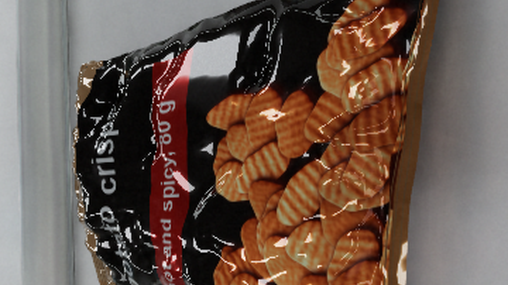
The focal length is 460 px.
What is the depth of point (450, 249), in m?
0.185
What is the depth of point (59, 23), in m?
0.437
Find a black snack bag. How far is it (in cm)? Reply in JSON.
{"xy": [292, 155], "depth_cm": 18.2}
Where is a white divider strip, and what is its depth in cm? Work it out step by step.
Location: (37, 201)
Edge pixels: (18, 152), (71, 151)
Size in the image = sqrt((71 - 18)^2 + (152 - 151)^2) = 53 px
True size: about 4.6 cm
Depth = focal length * true size / size in the image = 460 * 4.6 / 53 = 39.9 cm
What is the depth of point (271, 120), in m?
0.190
